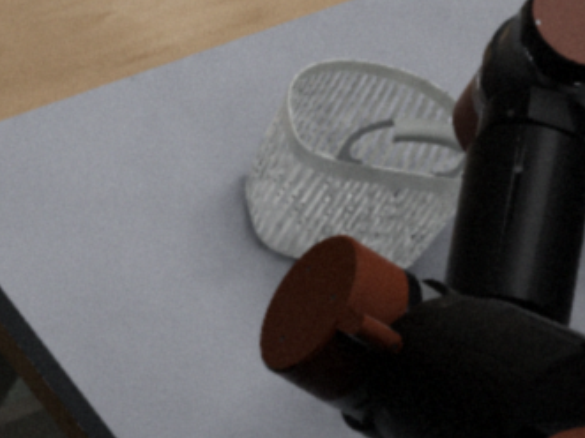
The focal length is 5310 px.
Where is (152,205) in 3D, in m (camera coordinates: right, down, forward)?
(-0.088, -0.008, 3.348)

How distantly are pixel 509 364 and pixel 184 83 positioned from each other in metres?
0.661

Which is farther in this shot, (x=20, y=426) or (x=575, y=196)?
(x=20, y=426)

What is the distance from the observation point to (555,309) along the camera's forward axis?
10.022 feet

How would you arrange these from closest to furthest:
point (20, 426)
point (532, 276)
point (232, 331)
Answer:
point (532, 276), point (232, 331), point (20, 426)

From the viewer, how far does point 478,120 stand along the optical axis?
3.195 meters

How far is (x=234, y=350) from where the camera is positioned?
10.813ft

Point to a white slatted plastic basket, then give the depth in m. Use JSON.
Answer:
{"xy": [320, 168], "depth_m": 3.313}

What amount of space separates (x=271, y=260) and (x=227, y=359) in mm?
100

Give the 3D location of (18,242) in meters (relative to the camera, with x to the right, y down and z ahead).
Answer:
(-0.169, 0.015, 3.275)

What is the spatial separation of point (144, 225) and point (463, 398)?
53.5 cm

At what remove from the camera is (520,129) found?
311.1 centimetres

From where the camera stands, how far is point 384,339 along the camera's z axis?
2.927m

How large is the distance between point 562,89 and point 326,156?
220 millimetres

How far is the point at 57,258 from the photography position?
10.763 feet

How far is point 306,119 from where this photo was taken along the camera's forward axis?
3.408 metres

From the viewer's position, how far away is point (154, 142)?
338.6cm

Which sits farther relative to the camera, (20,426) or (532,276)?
(20,426)
